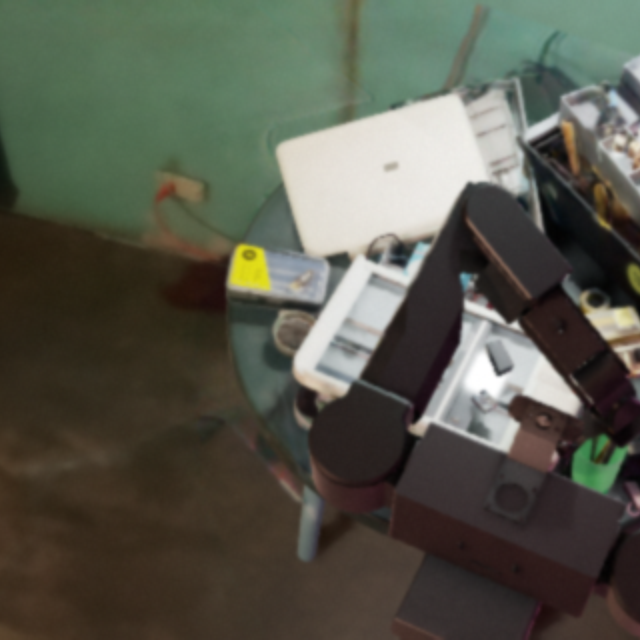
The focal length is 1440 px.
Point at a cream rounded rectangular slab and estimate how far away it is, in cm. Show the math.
Pixel: (381, 193)
Edges: (292, 208), (479, 155)
Size in pixels = sqrt((479 - 292)^2 + (208 - 155)^2) = 194 px
Physical size: about 34.6 cm
Distance = focal length * physical size / size in pixels = 1440 * 34.6 / 194 = 256.8 cm
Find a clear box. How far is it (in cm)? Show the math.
Pixel: (277, 271)
Edges: (228, 269), (325, 289)
Size in pixels = sqrt((325 - 228)^2 + (289 - 269)^2) = 99 px
Physical size: about 16.4 cm
Distance = focal length * physical size / size in pixels = 1440 * 16.4 / 99 = 238.5 cm
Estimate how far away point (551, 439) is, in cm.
173.0
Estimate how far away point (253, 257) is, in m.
2.41
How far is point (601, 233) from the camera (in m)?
2.50
